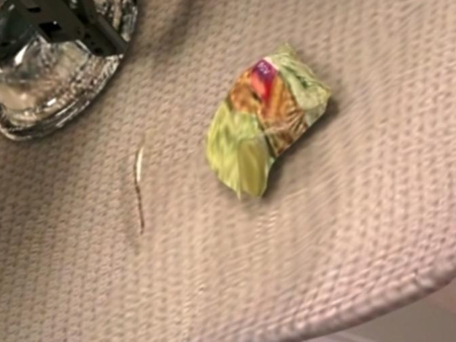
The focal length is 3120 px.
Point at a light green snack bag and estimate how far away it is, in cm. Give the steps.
Pixel: (243, 158)
Endpoints: (218, 178), (304, 64)
Size in pixels = sqrt((304 - 218)^2 + (178 - 64)^2) = 143 px
Actual size ≈ 8.7 cm
Depth = focal length * actual size / size in pixels = 3120 * 8.7 / 143 = 189.8 cm
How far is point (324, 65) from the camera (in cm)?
189.7
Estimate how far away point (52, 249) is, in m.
1.99
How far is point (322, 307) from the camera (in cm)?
176.6
